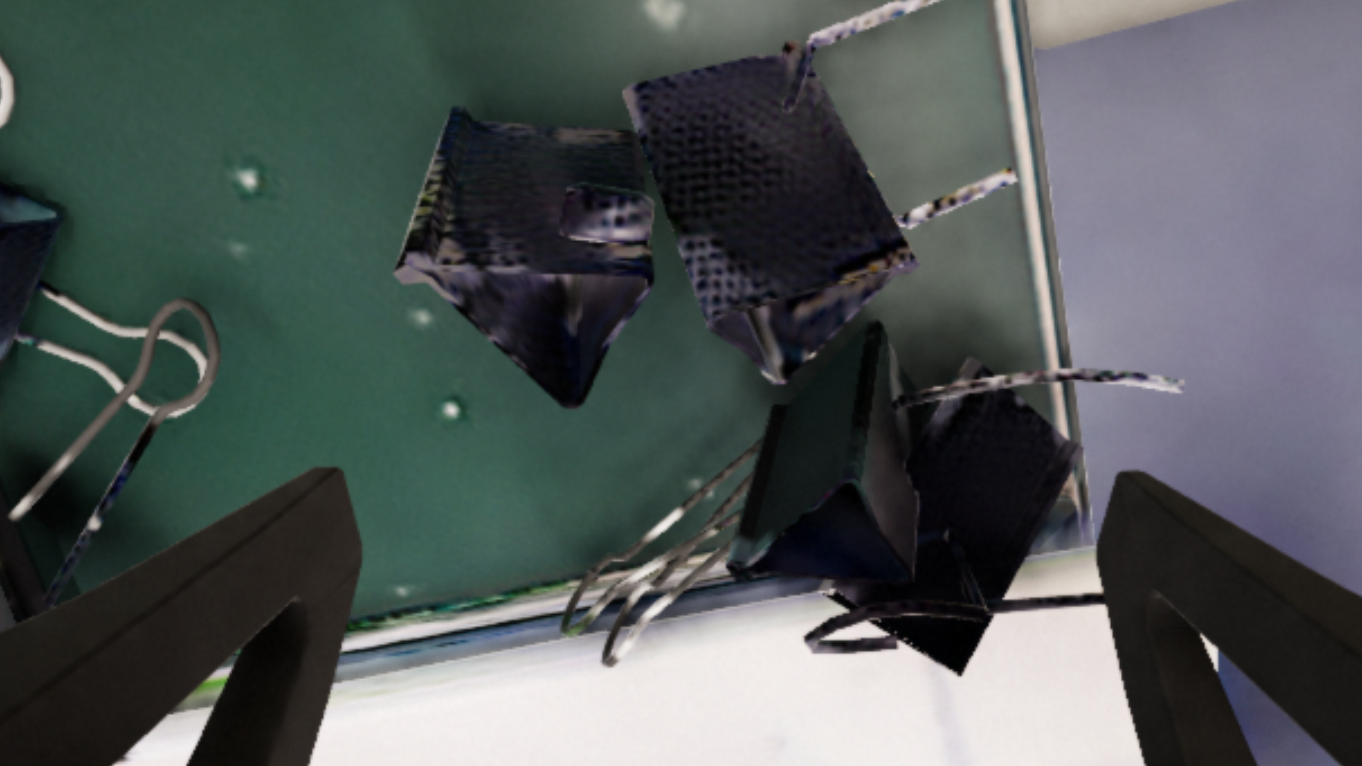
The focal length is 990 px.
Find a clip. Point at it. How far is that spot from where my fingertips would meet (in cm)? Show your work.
Where the fingertips would meet: pixel (740, 509), depth ≈ 11.8 cm
Clip: pixel (879, 513), depth ≈ 16.5 cm
Forward = object depth − fingertip depth = 16.5 − 11.8 = 4.7 cm
Right of the fingertips ≈ 2.0 cm
Down from the fingertips ≈ 0.9 cm
Straight-line distance = √(forward² + right² + down²) = √(4.7² + 2.0² + 0.9²) = 5.2 cm
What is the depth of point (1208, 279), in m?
1.05
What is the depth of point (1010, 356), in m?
0.21
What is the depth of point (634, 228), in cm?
13.6
